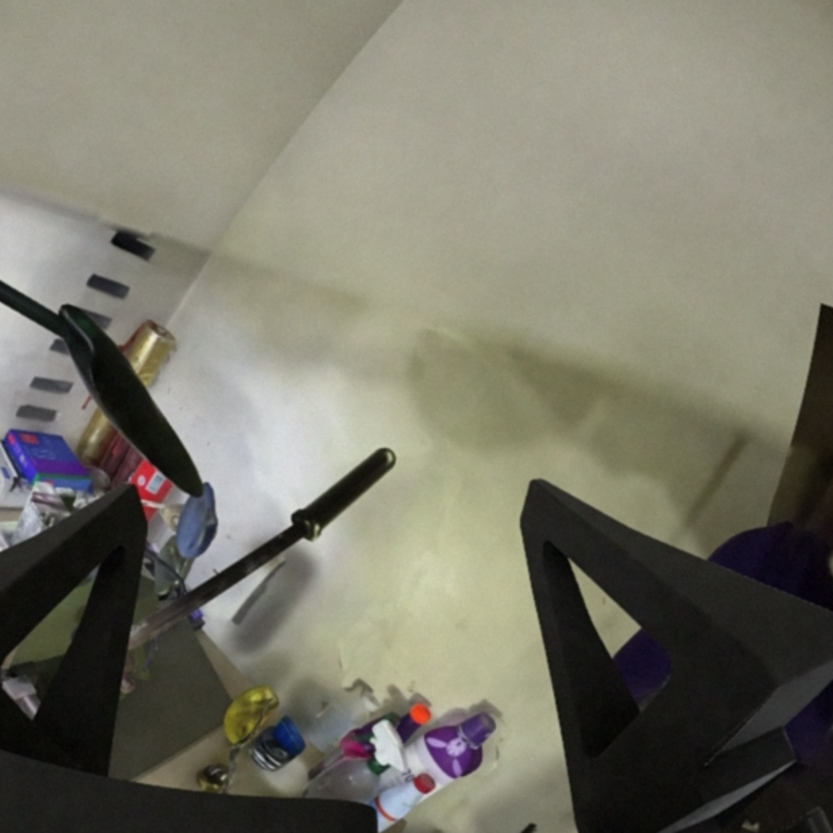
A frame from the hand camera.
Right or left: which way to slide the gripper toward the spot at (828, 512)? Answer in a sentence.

For the spot at (828, 512), it's right.

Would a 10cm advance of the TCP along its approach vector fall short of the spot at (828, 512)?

no

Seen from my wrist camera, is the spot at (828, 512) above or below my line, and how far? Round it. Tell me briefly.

Around 11cm down, I think.

